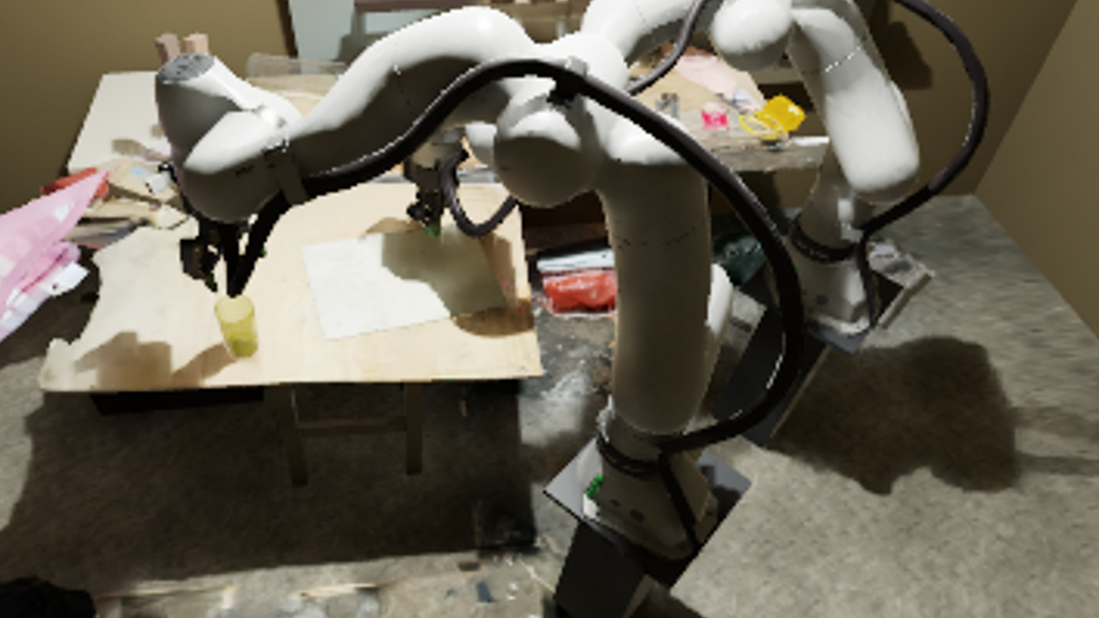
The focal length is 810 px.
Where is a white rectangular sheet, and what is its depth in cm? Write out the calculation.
Location: (417, 287)
Endpoints: (313, 294), (486, 262)
Span in pixels = sqrt((486 - 313)**2 + (294 - 262)**2) = 176 px
True span ~ 33.1 cm
Depth = focal length * true span / span in pixels = 810 * 33.1 / 176 = 152.3 cm
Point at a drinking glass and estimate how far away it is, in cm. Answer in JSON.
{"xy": [243, 324], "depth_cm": 130.7}
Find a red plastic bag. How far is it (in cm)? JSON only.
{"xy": [557, 290], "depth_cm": 210.4}
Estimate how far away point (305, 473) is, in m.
1.763
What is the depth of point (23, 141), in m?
2.005
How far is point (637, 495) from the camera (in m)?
1.165
